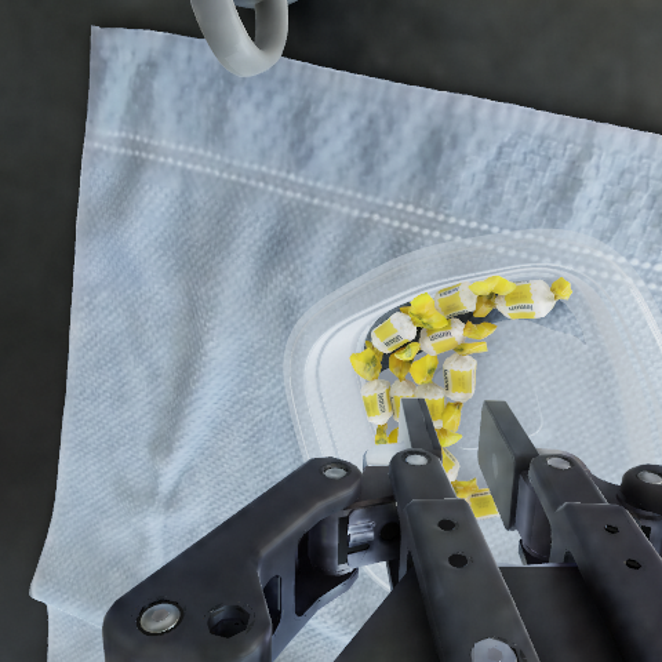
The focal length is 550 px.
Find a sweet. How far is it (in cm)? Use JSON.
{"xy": [462, 382], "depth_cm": 28.4}
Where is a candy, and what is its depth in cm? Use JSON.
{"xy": [386, 338], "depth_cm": 28.8}
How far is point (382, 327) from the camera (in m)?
0.288
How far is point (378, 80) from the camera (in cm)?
27.0
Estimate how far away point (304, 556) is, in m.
0.125
